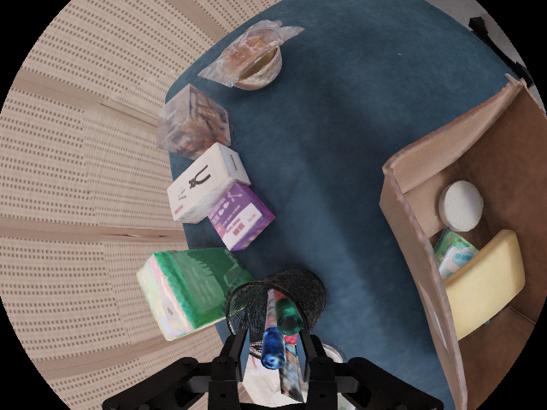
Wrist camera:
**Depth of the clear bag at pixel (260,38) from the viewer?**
231mm.

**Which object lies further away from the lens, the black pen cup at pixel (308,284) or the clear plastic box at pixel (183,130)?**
The clear plastic box.

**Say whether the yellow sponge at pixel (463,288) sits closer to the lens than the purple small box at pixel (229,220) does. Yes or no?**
Yes.

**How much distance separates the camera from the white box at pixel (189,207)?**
276mm.

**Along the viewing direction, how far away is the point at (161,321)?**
168mm.

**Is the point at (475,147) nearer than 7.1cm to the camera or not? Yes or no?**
No.

